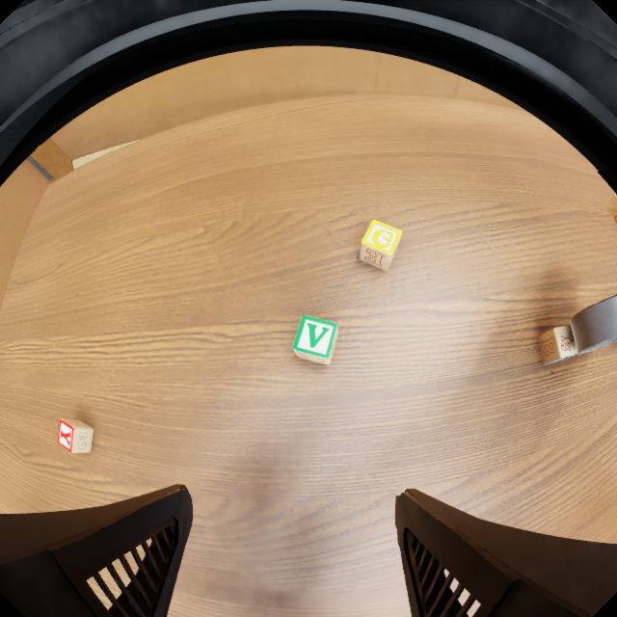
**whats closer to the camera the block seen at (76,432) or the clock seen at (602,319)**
clock

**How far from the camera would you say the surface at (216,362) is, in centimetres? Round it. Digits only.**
25

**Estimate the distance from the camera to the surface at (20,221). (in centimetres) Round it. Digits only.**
37

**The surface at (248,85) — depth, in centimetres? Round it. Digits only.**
36

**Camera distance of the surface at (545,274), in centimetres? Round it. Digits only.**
25

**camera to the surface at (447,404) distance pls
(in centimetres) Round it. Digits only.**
22

